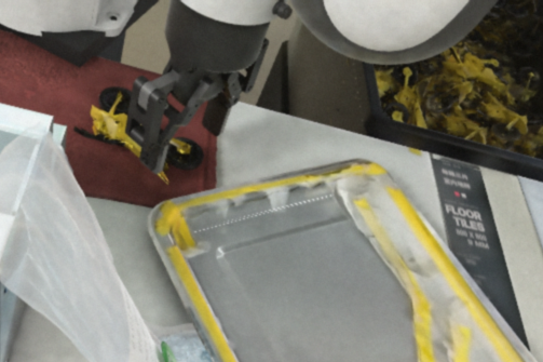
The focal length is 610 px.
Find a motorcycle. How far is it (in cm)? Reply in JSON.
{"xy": [491, 111], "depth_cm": 87.2}
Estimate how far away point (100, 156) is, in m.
0.55
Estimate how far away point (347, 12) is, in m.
0.28
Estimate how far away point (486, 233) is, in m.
0.63
